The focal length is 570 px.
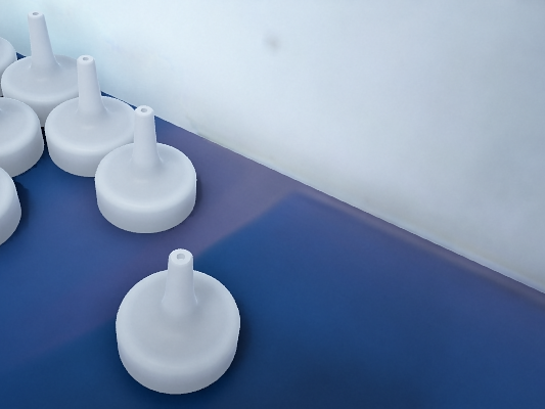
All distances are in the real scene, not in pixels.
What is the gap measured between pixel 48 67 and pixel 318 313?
0.129 meters

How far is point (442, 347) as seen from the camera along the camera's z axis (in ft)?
0.544

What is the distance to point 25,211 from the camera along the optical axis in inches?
7.07

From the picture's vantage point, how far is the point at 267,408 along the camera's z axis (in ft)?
0.479

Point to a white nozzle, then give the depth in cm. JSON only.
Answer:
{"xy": [178, 310], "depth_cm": 13.9}

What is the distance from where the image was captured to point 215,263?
176 mm

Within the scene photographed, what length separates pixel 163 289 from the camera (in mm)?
151

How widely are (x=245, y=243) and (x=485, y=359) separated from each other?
7.8 centimetres

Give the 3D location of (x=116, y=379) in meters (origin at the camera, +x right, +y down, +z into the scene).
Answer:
(-0.040, 0.045, 0.146)

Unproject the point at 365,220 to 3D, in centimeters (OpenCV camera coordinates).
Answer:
(3.2, 0.5, 19.7)

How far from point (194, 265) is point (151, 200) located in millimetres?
24

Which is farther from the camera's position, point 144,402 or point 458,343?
point 458,343

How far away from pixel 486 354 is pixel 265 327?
0.064 m

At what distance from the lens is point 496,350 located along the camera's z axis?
0.168 metres

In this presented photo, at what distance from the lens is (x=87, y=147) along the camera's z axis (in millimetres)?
186

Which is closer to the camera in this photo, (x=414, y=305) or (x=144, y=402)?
(x=144, y=402)

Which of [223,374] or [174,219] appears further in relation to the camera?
[174,219]

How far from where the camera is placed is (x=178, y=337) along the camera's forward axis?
14.1cm
